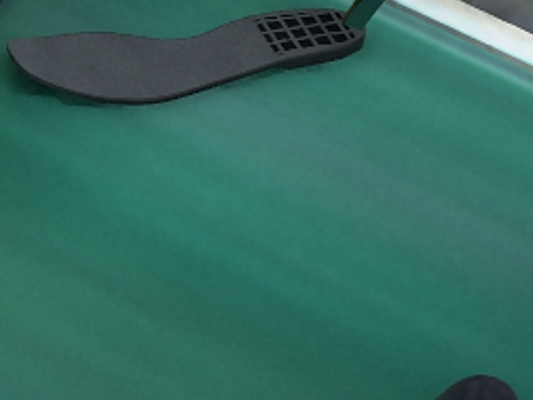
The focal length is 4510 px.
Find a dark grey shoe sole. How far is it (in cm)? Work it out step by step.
Position in the image: (94, 66)
Opposite edges: (29, 77), (363, 42)
Size in the image = √((363 - 29)² + (77 - 42)²) = 336 px
True size ≈ 25.6 cm
Depth = focal length × true size / size in the image = 4510 × 25.6 / 336 = 343.6 cm
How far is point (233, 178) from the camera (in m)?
3.159
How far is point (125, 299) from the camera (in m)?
3.039
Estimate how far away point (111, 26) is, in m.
3.309
